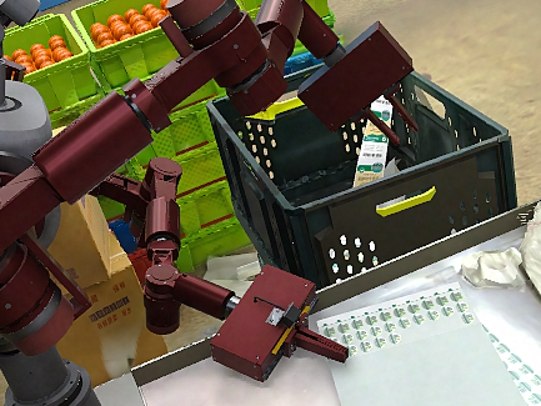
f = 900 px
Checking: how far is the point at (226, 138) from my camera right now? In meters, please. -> 1.83 meters.
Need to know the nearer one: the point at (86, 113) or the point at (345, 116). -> The point at (86, 113).
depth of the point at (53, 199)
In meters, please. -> 0.99 meters.
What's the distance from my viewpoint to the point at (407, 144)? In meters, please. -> 2.01 meters.
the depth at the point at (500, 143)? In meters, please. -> 1.51 meters.
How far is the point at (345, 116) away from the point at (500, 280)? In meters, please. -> 0.35 meters.
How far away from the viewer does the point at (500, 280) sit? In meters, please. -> 1.32 meters.
